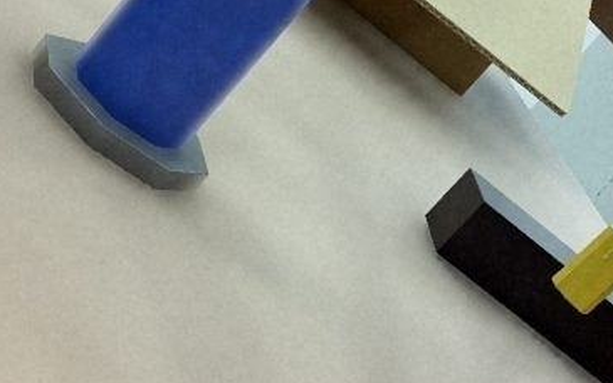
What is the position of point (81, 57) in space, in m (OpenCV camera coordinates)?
(-0.051, -0.030, 0.337)

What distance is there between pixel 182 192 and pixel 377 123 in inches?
8.79

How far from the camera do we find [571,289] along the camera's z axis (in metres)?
0.39

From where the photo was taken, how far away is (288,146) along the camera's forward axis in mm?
440

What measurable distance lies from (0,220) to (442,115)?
0.43 m

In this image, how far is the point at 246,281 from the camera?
326mm

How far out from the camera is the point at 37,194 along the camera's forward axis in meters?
0.28

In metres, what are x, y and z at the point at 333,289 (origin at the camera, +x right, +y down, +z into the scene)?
(0.007, 0.024, 0.365)

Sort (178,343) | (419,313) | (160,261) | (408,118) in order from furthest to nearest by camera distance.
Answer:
(408,118) > (419,313) > (160,261) > (178,343)

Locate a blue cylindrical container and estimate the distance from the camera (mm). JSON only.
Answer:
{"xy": [234, 12], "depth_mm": 321}

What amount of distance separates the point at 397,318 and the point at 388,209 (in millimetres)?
88

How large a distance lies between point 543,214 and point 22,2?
1.115ft

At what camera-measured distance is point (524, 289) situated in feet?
1.53

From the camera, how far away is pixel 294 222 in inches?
15.19

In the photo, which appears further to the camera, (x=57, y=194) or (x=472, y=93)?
(x=472, y=93)

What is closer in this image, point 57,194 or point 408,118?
point 57,194

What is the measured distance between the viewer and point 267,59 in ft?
1.68

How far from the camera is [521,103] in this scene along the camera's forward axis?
0.90 meters
